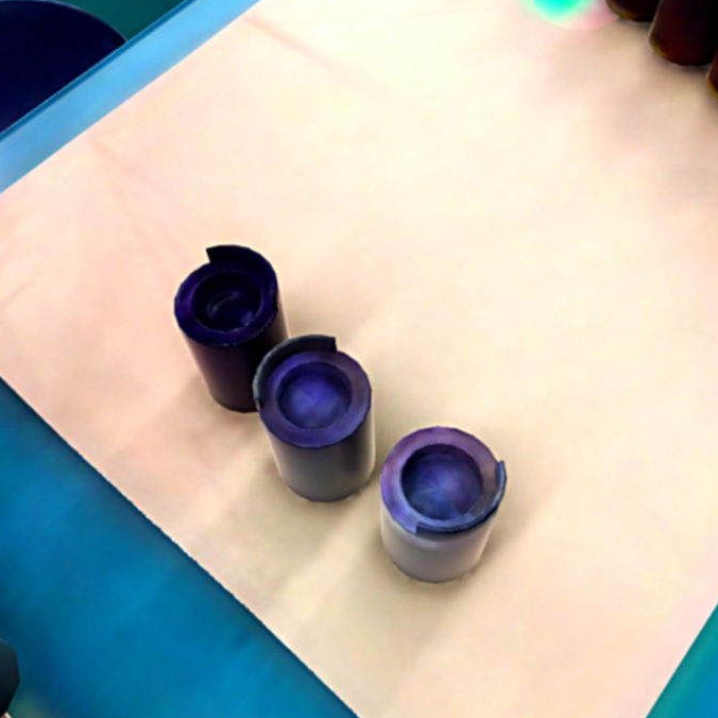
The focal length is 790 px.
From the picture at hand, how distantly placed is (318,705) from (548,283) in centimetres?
15.6

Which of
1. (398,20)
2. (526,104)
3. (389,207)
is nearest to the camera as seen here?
(389,207)

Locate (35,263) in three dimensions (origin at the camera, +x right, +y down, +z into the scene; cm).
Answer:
(-11.8, -3.5, 28.7)

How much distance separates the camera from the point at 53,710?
215 millimetres

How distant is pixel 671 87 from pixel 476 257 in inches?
4.55

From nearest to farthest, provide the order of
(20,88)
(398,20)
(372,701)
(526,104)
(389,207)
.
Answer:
(372,701) → (389,207) → (526,104) → (398,20) → (20,88)

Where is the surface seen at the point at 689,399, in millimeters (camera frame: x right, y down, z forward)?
(105, 13, 251)

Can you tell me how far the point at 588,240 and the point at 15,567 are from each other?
21.8cm

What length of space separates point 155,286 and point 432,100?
5.28 inches

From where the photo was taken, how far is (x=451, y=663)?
21.5 centimetres

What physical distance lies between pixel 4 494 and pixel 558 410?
17.7 cm

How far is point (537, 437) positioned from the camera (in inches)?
9.71

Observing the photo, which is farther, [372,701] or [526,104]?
[526,104]

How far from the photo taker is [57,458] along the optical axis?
252mm

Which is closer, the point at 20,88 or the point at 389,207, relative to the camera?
the point at 389,207

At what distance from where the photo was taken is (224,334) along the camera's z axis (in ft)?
0.713

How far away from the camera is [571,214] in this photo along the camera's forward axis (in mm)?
289

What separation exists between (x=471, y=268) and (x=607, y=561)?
109 millimetres

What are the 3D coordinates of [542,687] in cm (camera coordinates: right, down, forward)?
(4.9, 8.9, 21.1)

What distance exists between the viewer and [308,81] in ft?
1.076

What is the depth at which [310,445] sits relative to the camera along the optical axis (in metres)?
0.200

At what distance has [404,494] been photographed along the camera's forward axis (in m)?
0.200

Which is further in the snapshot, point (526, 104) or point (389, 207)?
point (526, 104)
